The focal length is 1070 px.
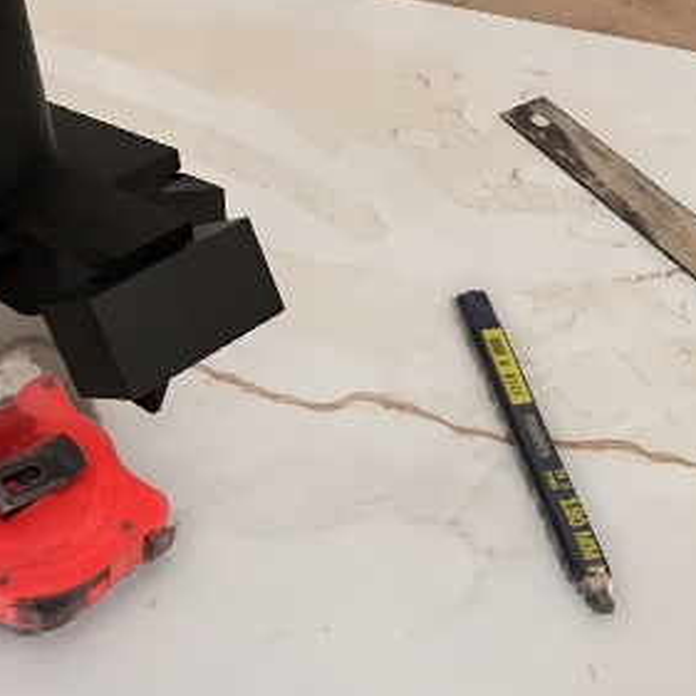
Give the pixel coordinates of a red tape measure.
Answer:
(13,471)

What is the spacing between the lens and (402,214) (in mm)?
508

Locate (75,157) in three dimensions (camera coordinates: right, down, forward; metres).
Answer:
(-0.075, -0.053, 0.288)

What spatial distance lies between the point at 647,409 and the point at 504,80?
0.219 metres

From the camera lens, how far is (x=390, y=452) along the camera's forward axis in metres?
0.419

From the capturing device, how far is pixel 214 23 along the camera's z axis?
1.882ft

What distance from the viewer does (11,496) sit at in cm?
32.3

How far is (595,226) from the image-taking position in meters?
0.531

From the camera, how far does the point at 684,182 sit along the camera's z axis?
56.8cm

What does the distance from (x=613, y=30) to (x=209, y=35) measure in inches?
10.14

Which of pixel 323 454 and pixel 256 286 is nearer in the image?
pixel 256 286

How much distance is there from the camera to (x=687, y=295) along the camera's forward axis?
513 mm

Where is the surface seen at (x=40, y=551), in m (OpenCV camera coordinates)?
(-0.095, 0.062, 0.321)

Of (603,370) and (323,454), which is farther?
(603,370)

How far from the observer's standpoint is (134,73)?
20.99 inches

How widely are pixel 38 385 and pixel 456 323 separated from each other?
7.45 inches

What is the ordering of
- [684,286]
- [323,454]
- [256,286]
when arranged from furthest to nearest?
[684,286] → [323,454] → [256,286]

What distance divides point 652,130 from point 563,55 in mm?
69
